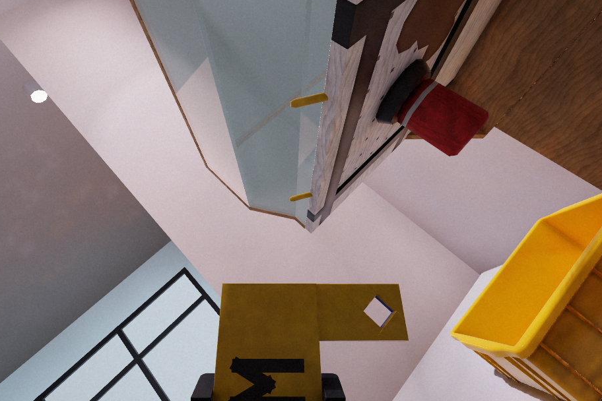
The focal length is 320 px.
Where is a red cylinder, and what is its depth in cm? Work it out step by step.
Location: (457, 122)
Edges: (392, 84), (466, 144)
Size in the image = sqrt((466 - 392)^2 + (144 - 84)^2) = 95 px
Actual size ≈ 5.5 cm
Depth = focal length * actual size / size in the image = 320 * 5.5 / 95 = 18.5 cm
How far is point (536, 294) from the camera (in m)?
0.450
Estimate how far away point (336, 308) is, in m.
0.144
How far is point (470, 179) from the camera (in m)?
0.631
